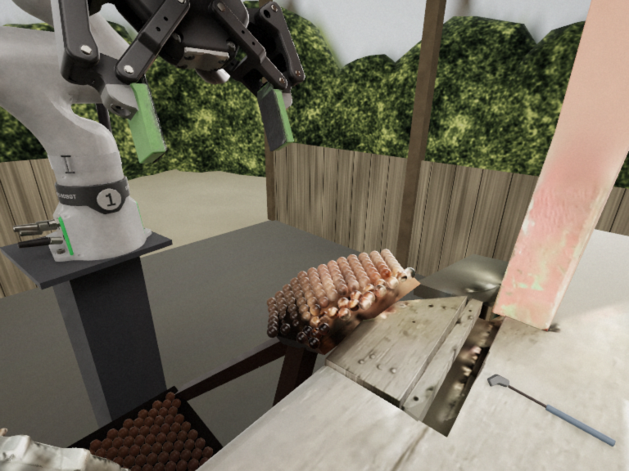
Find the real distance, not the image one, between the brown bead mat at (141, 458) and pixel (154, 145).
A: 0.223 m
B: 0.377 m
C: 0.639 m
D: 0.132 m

C: 0.639 m

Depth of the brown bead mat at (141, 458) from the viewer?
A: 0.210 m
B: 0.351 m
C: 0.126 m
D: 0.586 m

D: 0.586 m

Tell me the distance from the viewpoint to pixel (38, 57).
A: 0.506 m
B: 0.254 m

A: 0.506 m

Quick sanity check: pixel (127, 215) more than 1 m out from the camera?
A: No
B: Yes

A: No

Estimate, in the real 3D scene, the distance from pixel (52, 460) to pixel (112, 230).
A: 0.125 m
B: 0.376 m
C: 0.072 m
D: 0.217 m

B: 0.376 m

